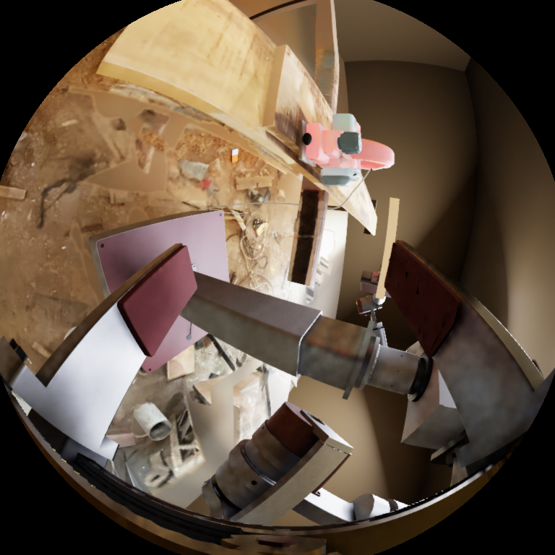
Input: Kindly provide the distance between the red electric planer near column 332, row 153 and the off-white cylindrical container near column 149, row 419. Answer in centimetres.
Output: About 144.4 cm apart.
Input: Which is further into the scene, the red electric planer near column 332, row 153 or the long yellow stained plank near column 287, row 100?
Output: The farther one is the red electric planer.
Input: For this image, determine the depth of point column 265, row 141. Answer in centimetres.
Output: Roughly 24.5 cm.
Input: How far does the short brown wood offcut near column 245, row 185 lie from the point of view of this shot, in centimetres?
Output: About 134.3 cm.
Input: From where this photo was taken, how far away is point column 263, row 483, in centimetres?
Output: Estimated at 10.5 cm.
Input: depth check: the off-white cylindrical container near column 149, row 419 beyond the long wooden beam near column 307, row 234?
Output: Yes.
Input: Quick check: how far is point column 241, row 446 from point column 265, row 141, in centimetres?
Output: Best guess: 37.5 cm.
